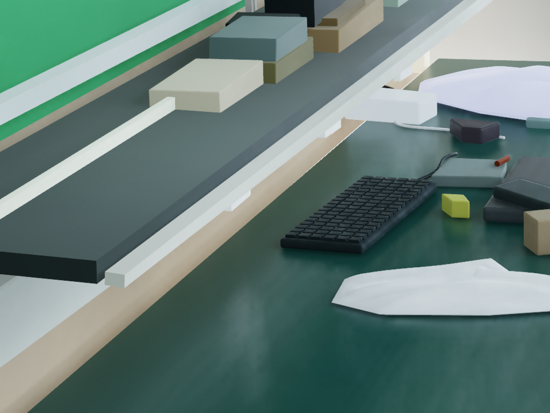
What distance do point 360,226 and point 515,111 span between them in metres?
0.767

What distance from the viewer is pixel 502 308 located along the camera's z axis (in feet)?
8.170

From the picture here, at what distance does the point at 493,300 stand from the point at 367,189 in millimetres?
551

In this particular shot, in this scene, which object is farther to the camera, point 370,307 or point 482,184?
point 482,184

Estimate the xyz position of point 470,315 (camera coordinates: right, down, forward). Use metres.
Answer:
(0.247, 0.137, 2.495)

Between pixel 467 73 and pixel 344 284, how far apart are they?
1229mm

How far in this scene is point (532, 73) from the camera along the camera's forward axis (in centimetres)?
360.3

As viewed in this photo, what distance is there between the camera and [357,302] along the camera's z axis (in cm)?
253.6

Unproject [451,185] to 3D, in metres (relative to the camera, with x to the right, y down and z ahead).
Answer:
(0.277, -0.033, 3.089)

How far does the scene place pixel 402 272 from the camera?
262.6cm

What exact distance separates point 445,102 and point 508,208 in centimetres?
77.1

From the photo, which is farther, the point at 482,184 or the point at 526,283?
the point at 482,184

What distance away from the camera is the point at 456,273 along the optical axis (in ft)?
8.502

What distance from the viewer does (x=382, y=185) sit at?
3.044 meters

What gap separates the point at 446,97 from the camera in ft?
11.910

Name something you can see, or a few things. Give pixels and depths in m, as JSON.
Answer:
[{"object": "keyboard", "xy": [338, 225], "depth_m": 2.840}, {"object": "white sheet", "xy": [383, 291], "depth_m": 2.548}, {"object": "yellow block", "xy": [455, 203], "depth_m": 2.917}]

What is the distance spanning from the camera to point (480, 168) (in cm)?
312.2

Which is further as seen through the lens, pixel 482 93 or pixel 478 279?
pixel 482 93
